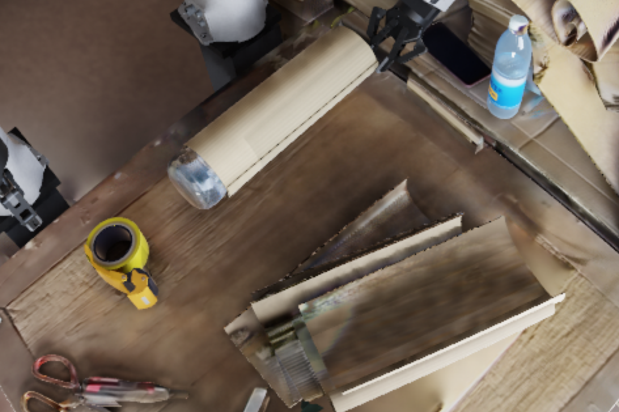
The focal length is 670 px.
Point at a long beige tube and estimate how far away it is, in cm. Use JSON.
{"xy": [232, 162], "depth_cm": 114.9}
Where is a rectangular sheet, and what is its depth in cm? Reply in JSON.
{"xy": [490, 288], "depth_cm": 108.9}
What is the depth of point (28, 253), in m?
1.254
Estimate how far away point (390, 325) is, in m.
1.083
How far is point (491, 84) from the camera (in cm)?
112.5
